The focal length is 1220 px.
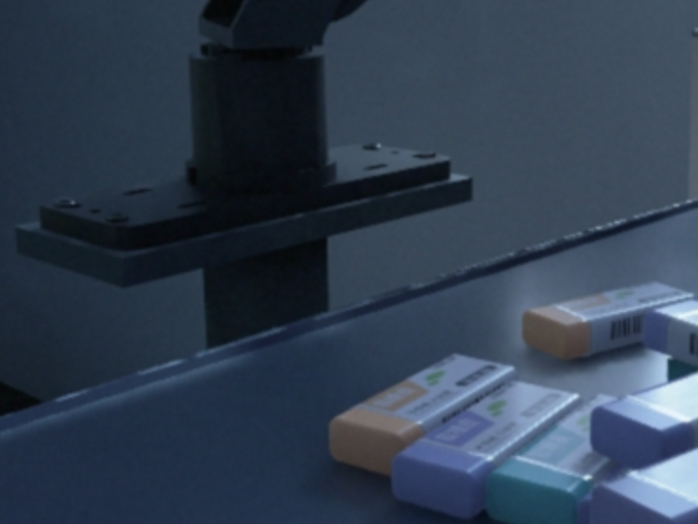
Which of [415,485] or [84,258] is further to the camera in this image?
[84,258]

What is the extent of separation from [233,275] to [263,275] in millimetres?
19

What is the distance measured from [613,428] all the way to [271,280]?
31.1cm

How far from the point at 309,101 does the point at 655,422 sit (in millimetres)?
315

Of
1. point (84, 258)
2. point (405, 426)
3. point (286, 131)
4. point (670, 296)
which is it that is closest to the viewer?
point (405, 426)

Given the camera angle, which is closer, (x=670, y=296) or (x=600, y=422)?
(x=600, y=422)

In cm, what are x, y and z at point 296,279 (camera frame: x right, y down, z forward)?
(-2.5, 0.8, 56.7)

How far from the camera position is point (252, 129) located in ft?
1.75

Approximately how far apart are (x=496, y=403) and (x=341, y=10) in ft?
0.90

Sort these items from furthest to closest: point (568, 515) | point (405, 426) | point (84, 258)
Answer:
point (84, 258)
point (405, 426)
point (568, 515)

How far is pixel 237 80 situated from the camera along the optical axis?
20.76 inches

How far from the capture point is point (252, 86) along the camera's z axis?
0.53 metres

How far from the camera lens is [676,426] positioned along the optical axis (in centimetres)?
25.4

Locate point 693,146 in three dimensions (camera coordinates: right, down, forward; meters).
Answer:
(0.442, -0.148, 1.544)

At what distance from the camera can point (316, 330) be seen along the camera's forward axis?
39.5 cm

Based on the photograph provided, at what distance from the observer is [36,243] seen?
1.704 feet

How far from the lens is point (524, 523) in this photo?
25.7 cm

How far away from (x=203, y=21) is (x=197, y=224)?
11.8 cm

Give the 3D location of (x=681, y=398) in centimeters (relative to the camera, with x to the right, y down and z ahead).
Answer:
(7.4, 3.0, 26.8)

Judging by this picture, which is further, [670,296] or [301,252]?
[301,252]

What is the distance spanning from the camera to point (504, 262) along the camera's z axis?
18.22 inches

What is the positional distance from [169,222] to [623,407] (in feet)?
0.88

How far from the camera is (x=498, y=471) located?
26.0 cm
